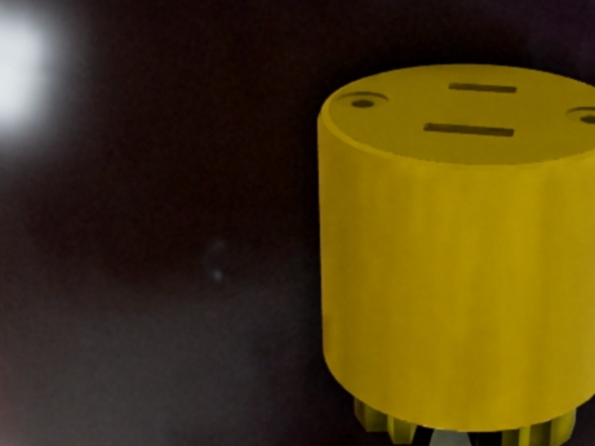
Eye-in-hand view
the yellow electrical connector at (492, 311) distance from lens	9.2 cm
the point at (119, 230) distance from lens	11.9 cm
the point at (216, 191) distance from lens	11.9 cm
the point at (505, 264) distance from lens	9.0 cm
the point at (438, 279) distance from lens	9.2 cm
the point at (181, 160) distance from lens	11.7 cm
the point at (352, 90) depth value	10.5 cm
